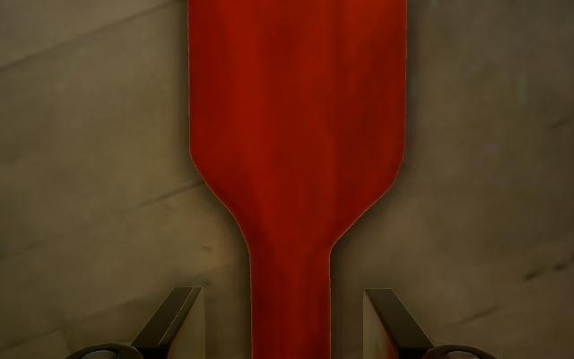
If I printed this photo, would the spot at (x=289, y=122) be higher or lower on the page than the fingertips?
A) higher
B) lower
A
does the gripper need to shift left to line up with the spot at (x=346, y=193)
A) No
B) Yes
A
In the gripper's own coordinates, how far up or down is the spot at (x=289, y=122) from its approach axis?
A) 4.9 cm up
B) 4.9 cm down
A
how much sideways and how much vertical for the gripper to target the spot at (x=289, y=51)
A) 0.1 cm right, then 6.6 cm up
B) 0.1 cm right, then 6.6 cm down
A
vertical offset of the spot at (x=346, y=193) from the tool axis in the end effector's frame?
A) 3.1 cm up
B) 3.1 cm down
A
